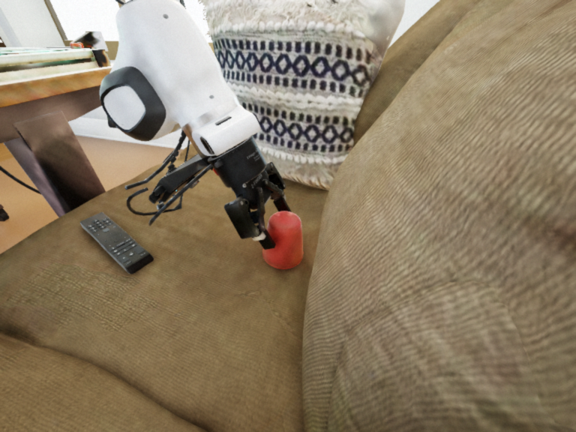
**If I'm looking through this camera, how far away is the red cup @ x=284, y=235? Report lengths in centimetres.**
39.0

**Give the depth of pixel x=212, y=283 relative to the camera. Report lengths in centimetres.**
39.5

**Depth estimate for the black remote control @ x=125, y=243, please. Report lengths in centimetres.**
43.2

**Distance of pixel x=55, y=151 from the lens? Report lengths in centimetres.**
51.1

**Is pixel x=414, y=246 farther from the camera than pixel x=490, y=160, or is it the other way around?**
pixel x=414, y=246

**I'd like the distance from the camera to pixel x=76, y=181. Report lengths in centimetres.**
56.3

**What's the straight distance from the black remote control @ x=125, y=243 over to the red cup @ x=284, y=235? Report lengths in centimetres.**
29.3

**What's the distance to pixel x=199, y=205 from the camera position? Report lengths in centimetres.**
55.9

